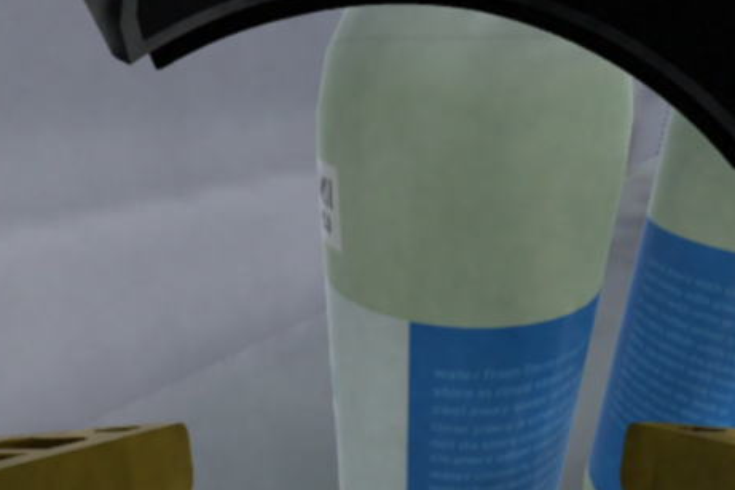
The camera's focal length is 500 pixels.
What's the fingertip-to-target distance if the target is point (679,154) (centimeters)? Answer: 10 cm.
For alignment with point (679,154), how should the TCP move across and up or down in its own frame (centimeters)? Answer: 7 cm to the right, then 6 cm up.
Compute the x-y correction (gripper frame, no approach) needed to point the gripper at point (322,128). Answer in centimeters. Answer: 2 cm to the left, then 6 cm up.
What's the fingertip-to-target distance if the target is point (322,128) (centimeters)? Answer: 6 cm.
